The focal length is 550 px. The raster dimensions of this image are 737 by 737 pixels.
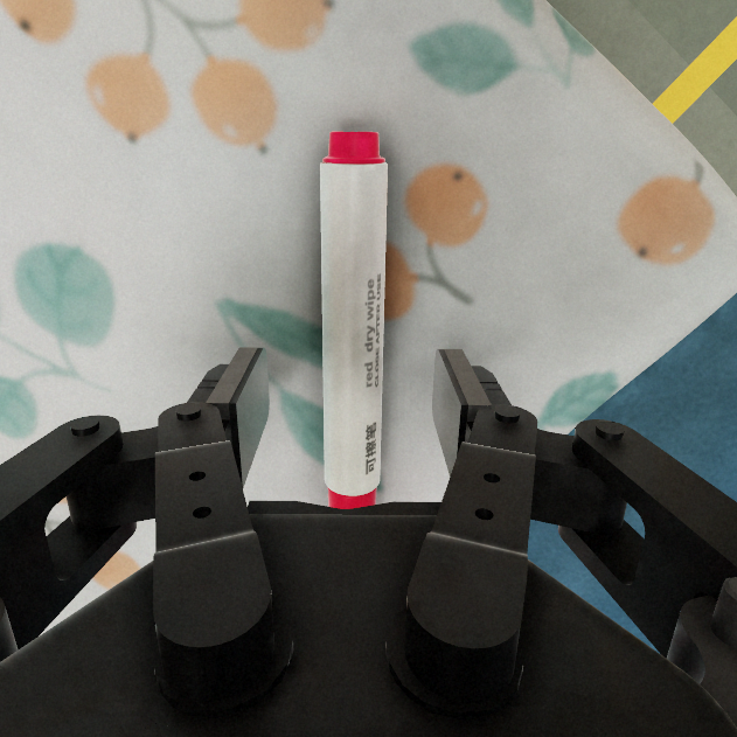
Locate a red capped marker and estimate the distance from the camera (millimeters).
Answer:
(359, 307), 143 millimeters

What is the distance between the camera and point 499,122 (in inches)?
5.60

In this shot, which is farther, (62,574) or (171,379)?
(171,379)

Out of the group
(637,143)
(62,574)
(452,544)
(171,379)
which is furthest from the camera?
(171,379)

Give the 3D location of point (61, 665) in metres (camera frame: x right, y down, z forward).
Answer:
(-0.033, 0.032, 0.060)

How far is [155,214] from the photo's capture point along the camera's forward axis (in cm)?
15.0

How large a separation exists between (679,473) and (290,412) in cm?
11.3

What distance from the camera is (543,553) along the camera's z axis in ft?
0.658

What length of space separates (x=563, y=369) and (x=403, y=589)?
118mm

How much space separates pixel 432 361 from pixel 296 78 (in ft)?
0.287

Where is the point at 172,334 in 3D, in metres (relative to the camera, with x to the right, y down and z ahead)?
(-0.060, -0.010, 0.164)

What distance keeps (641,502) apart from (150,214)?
13.7cm

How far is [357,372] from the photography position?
15.1cm

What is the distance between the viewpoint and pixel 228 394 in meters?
0.122

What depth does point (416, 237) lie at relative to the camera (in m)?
0.154

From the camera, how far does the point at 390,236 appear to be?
0.504 feet

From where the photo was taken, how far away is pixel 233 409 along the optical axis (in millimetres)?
118

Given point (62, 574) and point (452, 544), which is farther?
point (62, 574)
